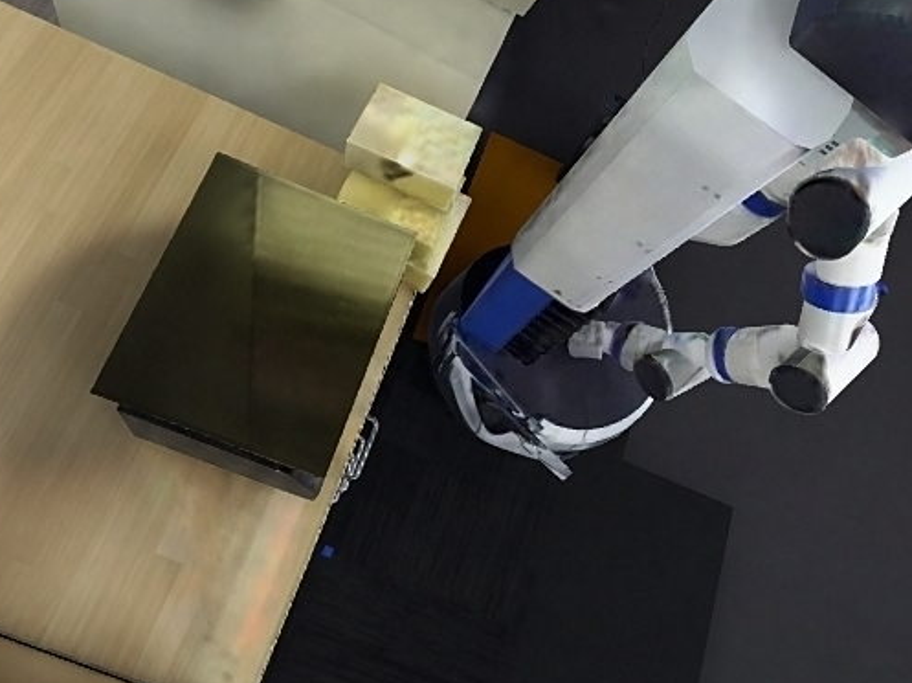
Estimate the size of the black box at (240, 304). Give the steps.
Actual size ≈ 27.2 cm
Opposite edges: (152, 271), (372, 355)
Size in pixels = √((372 - 152)² + (355 - 271)²) = 235 px
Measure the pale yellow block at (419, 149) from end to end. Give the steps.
Actual size ≈ 15.7 cm
Opposite edges: (357, 122), (463, 169)
Size in pixels = √((463 - 357)² + (169 - 122)²) = 116 px
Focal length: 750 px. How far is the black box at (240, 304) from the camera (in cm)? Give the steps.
Distance from the camera = focal length · actual size / size in pixels = 750 · 27.2 / 235 = 86.8 cm
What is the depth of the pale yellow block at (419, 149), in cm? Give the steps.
Distance from the camera = focal length · actual size / size in pixels = 750 · 15.7 / 116 = 101.5 cm
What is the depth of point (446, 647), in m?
1.817
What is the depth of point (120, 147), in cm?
110.3
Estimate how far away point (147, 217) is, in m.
1.080
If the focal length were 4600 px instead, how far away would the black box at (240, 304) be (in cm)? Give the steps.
Distance from the camera = focal length · actual size / size in pixels = 4600 · 27.2 / 235 = 532.4 cm
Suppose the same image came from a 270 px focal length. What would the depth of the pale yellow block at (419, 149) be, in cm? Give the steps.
Distance from the camera = focal length · actual size / size in pixels = 270 · 15.7 / 116 = 36.5 cm
